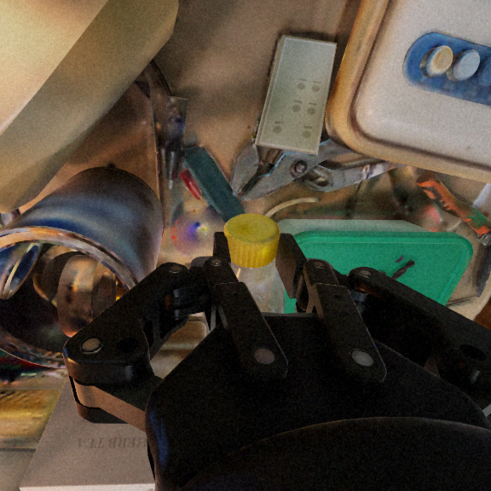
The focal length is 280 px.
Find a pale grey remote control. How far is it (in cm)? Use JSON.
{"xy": [298, 122], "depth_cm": 22.8}
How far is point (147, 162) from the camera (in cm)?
24.2
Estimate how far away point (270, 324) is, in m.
0.092
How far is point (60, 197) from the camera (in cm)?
17.5
